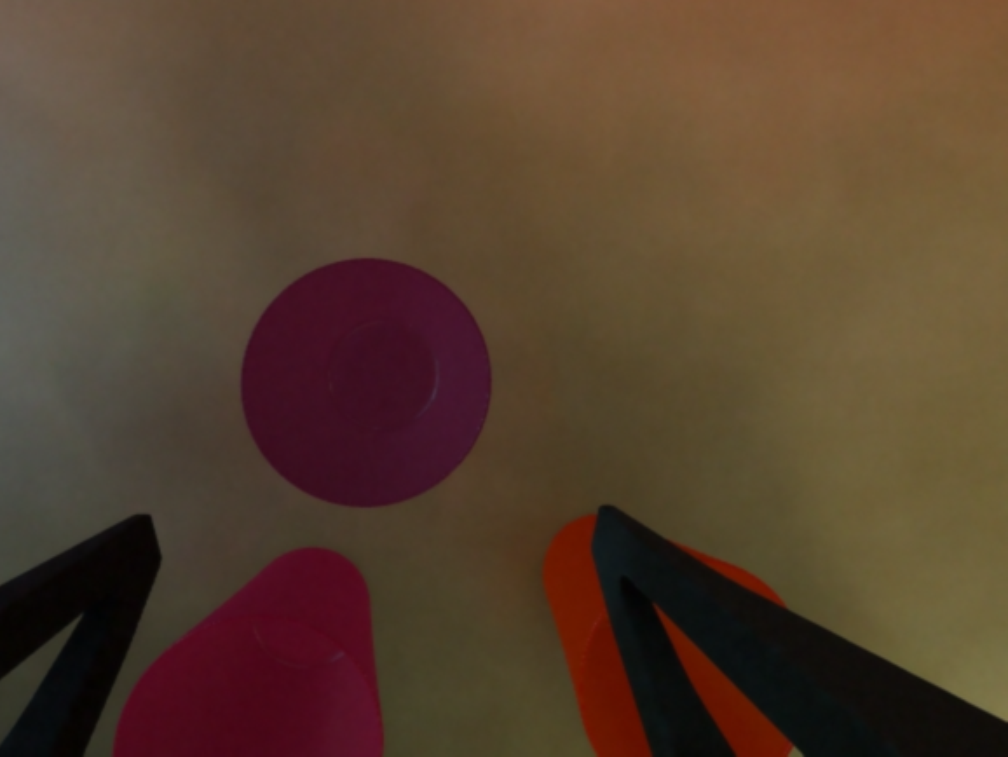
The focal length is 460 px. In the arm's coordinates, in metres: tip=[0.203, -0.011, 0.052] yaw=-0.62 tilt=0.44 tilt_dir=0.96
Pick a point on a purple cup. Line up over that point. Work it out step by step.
Purple cup: at (381, 382)
Spot straight below the gripper: (396, 456)
Error right in the image ≈ -0.009 m
Error up in the image ≈ 0.028 m
Image right, in the arm's axes = (cos(yaw), sin(yaw)) = (cos(-0.62), sin(-0.62)) = (0.814, -0.581)
Image up, in the arm's axes = (-sin(yaw), cos(yaw)) = (0.581, 0.814)
Move = error right · image right + error up · image up = -0.009 · (0.814, -0.581) + 0.028 · (0.581, 0.814) = (0.009, 0.028) m
New position = tip + move = (0.203, -0.011) + (0.009, 0.028) = (0.212, 0.017) m
Distance to move = √(0.009² + 0.028²) = 0.029 m
Lined up before the move (within 0.02 m)? 0.029 ≥ 0.02, so no
